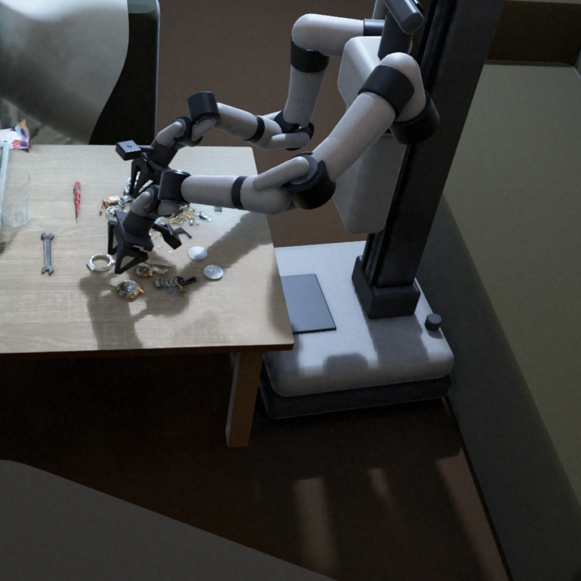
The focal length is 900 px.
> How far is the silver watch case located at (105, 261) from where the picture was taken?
I'd estimate 1.96 m.
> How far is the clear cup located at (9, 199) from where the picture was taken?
I'd estimate 1.94 m.
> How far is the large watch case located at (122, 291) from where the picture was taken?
I'd estimate 1.90 m.
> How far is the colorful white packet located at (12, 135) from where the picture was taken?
I'd estimate 2.24 m.
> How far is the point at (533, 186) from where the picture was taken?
I'd estimate 2.44 m.
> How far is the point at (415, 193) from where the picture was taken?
I'd estimate 2.03 m.
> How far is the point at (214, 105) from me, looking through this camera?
The point at (214, 105) sits about 1.91 m away.
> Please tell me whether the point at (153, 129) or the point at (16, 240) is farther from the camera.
That would be the point at (153, 129).
